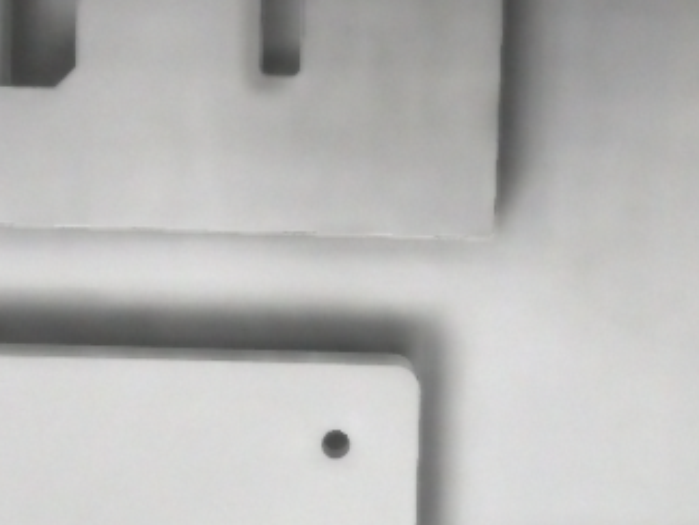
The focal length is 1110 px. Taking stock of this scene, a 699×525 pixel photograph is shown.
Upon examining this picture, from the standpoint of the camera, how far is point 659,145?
0.446 feet

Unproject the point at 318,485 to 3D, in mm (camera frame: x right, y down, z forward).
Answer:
(-4, 26, 131)

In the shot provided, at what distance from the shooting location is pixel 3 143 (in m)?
0.127

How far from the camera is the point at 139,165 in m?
0.127

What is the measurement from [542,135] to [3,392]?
0.234ft

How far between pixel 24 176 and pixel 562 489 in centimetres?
7.6

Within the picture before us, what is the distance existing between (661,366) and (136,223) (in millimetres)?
67

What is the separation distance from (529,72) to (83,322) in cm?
6.3

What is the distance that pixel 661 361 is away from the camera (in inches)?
5.44

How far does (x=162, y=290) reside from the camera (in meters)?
0.137

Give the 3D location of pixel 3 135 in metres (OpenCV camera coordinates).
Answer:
(-0.040, -0.015, 0.127)

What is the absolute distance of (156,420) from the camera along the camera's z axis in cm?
13.0

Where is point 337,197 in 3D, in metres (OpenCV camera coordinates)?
(-0.001, -0.007, 0.128)

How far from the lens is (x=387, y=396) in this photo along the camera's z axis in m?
0.130

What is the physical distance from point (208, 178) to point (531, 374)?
47mm

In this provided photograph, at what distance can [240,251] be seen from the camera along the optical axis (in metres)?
0.136

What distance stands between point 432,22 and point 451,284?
0.032 meters

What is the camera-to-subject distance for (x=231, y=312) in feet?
0.450
